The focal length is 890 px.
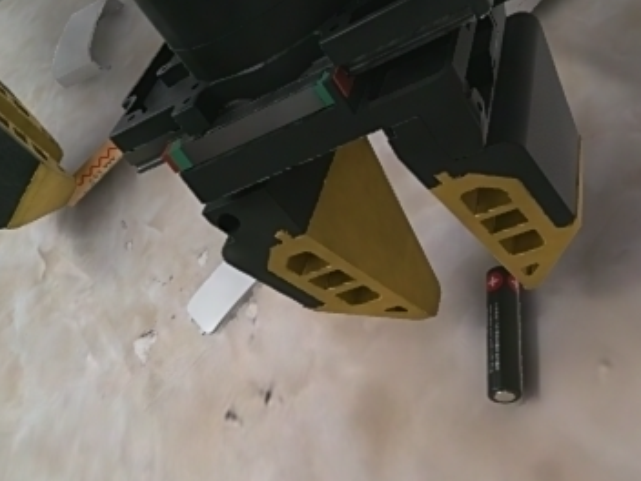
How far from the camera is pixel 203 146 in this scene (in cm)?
20.9

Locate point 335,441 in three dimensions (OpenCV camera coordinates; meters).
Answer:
(0.005, 0.065, 0.288)

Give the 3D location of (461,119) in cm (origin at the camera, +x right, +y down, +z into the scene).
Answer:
(2.9, -2.5, 18.7)

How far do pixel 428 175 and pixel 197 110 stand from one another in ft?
0.170

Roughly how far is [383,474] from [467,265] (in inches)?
2.93

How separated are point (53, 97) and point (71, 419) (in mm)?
244

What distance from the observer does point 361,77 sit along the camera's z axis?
0.655ft

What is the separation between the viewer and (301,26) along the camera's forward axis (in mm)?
191

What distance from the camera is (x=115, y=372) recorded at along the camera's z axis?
381mm

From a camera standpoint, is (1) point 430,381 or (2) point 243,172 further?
(1) point 430,381

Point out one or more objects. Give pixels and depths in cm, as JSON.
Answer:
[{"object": "black battery", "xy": [505, 308], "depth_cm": 26.2}]

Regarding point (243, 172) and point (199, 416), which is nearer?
point (243, 172)

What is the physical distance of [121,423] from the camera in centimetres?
36.1

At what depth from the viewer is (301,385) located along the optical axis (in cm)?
31.1

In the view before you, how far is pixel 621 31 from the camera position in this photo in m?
0.308

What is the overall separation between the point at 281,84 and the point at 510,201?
0.059 meters

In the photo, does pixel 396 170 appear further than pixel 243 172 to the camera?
Yes

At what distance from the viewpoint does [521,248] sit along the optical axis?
232 mm
